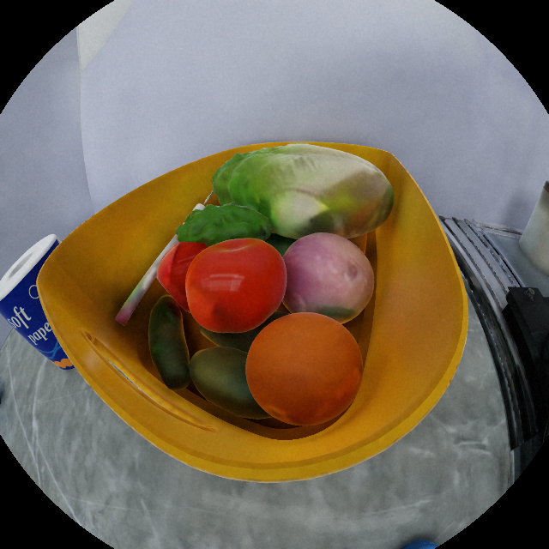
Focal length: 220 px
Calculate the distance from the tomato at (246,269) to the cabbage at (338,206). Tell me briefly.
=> approx 0.084 m
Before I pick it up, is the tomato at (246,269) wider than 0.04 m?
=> Yes.
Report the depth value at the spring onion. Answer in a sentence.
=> It's roughly 0.159 m from the lens.
